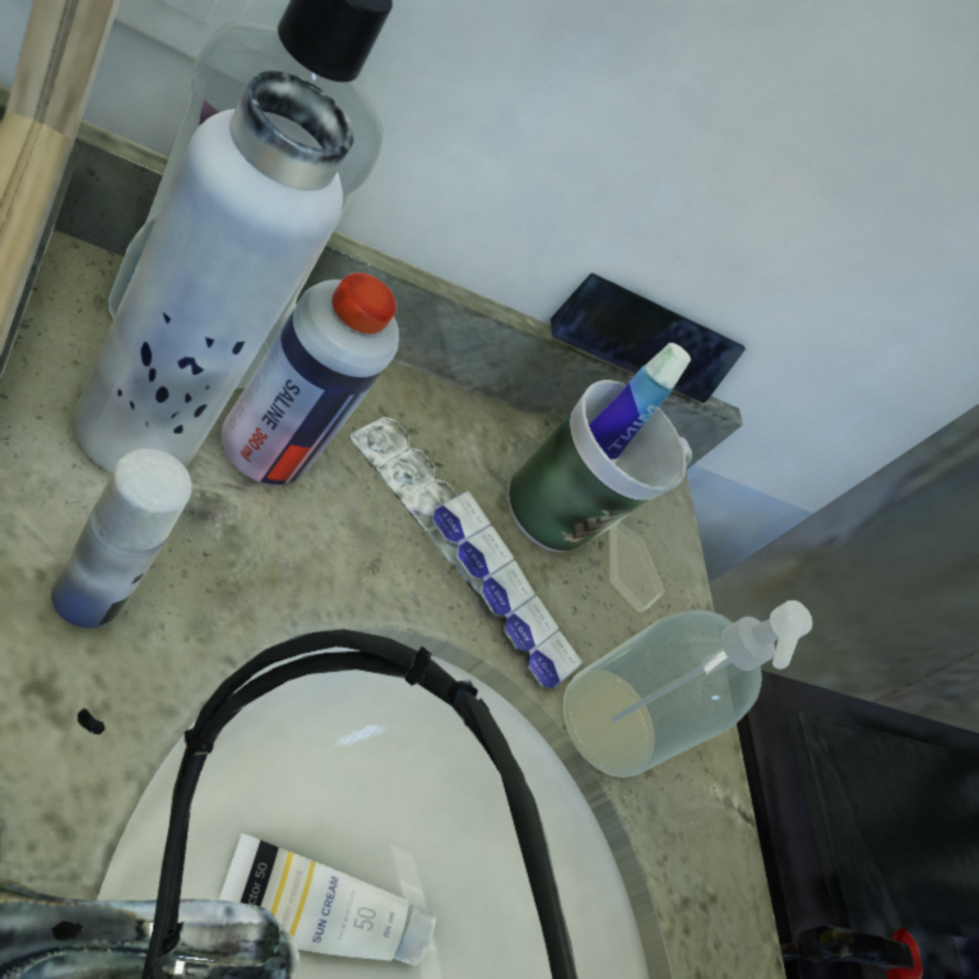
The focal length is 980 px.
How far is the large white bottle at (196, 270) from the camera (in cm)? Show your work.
Actual span ≈ 7.0 cm
Endpoints: (144, 248), (284, 308)
Apparent span = √((284 - 144)² + (308 - 248)²) = 152 px
Distance from the camera = focal length · actual span / apparent span = 980 · 7.0 / 152 = 45.1 cm
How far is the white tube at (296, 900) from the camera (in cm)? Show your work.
Actual span ≈ 11.6 cm
Endpoints: (228, 873), (398, 942)
Apparent span = √((398 - 228)² + (942 - 873)²) = 183 px
Distance from the camera = focal length · actual span / apparent span = 980 · 11.6 / 183 = 62.1 cm
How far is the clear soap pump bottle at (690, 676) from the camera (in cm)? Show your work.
Actual span ≈ 7.6 cm
Endpoints: (661, 618), (719, 734)
Apparent span = √((719 - 661)² + (734 - 618)²) = 130 px
Distance from the camera = focal length · actual span / apparent span = 980 · 7.6 / 130 = 57.3 cm
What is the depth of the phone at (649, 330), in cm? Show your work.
Actual span ≈ 5.6 cm
Endpoints: (631, 371), (661, 306)
Apparent span = √((661 - 631)² + (371 - 306)²) = 72 px
Distance from the camera = focal length · actual span / apparent span = 980 · 5.6 / 72 = 76.2 cm
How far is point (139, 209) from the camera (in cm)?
62.9
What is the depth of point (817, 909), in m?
0.697
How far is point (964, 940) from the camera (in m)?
0.703
